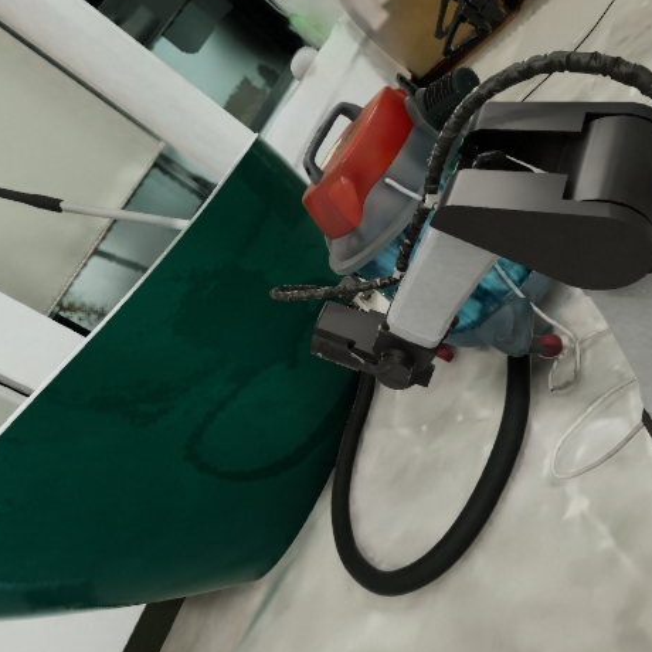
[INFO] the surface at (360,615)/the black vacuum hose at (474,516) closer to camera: black vacuum hose at (474,516)
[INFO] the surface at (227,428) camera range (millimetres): 1027
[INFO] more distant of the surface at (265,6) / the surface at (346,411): surface at (265,6)
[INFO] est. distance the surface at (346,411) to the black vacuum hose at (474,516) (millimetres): 538
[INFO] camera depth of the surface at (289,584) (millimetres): 1124
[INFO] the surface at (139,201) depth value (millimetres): 2022
